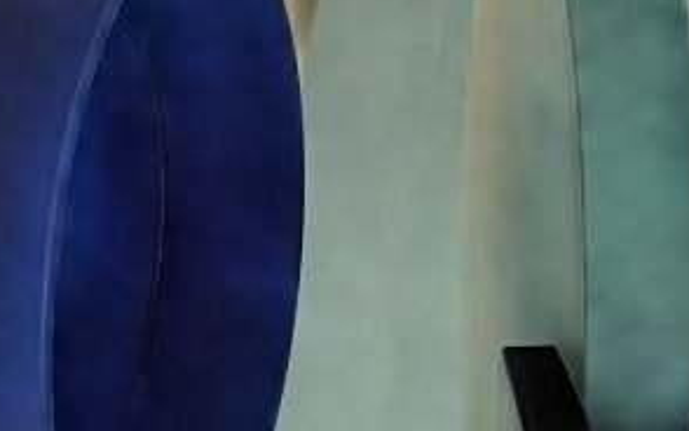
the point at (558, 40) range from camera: 161 millimeters.
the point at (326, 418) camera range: 411 millimeters.
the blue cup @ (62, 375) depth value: 264 millimeters.
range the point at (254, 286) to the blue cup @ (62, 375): 38 millimeters.
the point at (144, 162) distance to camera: 266 millimeters.
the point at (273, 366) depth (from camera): 261 millimeters.
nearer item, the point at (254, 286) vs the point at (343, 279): The point at (254, 286).
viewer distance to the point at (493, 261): 215 millimeters.
